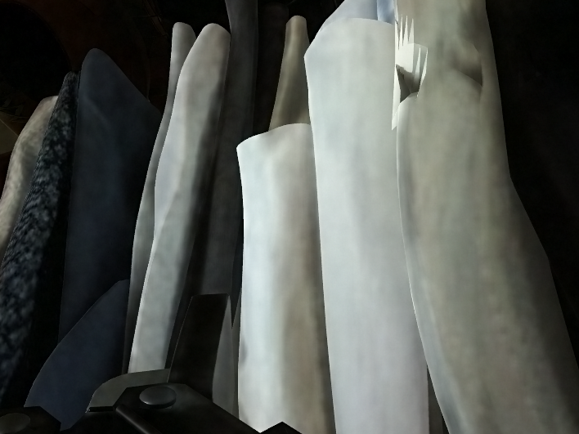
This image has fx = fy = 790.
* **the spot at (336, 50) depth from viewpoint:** 40.8 centimeters.
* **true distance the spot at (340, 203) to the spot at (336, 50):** 9.0 centimeters.
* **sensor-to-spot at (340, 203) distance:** 36.7 centimeters.
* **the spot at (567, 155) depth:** 26.9 centimeters.
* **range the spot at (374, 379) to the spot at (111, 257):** 19.0 centimeters.
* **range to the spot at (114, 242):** 45.9 centimeters.
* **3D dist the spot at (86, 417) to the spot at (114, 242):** 34.8 centimeters.
